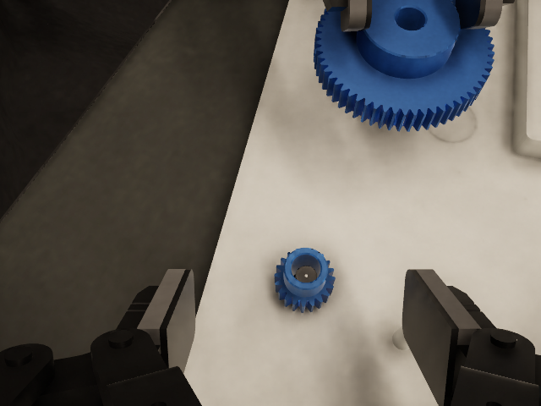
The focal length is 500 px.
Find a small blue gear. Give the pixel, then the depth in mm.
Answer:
[288,269], 176 mm

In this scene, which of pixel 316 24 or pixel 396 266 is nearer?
pixel 396 266

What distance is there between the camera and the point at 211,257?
20.6 centimetres

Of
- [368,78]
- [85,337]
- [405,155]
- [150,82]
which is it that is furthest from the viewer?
[150,82]

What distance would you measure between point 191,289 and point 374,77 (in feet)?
0.30

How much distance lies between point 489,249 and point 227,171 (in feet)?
0.37

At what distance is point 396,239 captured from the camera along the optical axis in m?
0.20

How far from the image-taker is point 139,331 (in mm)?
108

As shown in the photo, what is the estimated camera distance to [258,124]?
0.23m

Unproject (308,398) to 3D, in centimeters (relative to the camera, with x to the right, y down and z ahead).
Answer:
(1.3, 6.9, 17.7)

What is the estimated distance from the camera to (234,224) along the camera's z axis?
0.674ft

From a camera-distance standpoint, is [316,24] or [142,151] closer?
[142,151]

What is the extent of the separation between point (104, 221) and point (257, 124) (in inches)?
3.08

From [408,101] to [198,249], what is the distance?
10.1cm

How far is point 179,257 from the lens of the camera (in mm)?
207

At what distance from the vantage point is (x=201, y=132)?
0.23 meters

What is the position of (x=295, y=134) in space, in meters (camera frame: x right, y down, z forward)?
(0.011, -0.030, 0.223)

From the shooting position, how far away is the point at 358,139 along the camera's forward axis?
0.22 m
